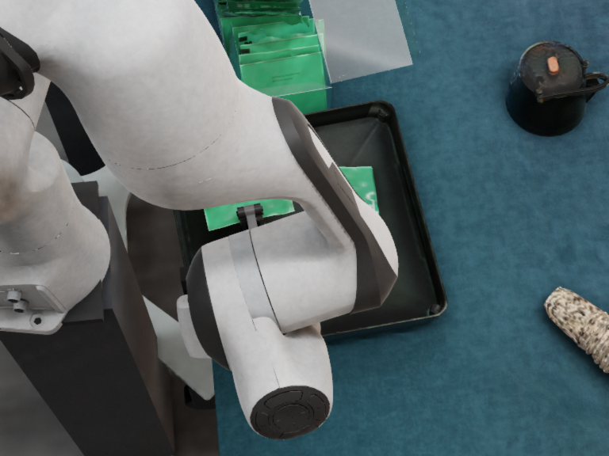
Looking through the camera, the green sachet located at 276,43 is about 1.42 metres away.
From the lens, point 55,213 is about 1.20 metres away.
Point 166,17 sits 0.75 metres from the camera.
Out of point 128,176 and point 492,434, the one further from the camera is point 492,434.
